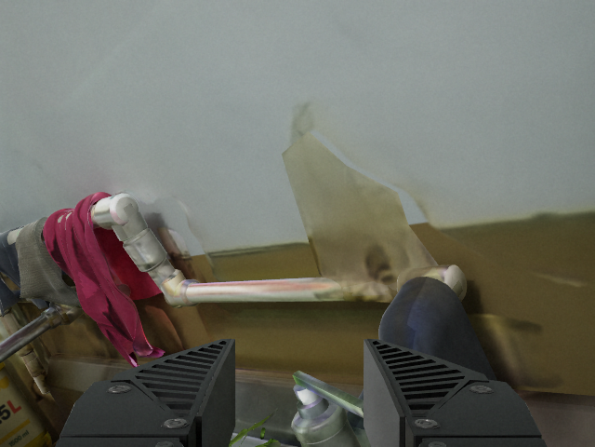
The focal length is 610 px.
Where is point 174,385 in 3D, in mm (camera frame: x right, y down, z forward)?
(-29, 38, 143)

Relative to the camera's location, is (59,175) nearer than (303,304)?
No

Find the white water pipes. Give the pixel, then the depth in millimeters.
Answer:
[165,275], 619 millimeters

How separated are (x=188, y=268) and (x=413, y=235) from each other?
309 millimetres

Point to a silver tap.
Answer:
[11,348]

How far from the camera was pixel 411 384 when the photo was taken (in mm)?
146

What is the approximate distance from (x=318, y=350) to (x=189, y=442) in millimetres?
476

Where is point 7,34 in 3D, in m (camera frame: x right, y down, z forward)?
(-0.321, -0.209, 0.674)

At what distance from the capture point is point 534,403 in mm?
429

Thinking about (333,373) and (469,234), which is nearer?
(469,234)

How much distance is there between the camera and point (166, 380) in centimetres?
14.8

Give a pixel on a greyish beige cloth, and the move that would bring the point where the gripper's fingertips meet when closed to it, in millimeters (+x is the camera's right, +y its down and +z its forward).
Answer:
(37, 280), offset (-330, 23, 580)

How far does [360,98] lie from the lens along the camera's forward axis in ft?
1.375

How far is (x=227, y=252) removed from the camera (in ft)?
1.974

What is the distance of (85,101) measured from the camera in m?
0.638

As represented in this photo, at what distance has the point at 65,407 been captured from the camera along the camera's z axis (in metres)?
1.031

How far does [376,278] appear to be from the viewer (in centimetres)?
44.2

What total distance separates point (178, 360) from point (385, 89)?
286 millimetres

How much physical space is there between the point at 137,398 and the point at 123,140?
527mm
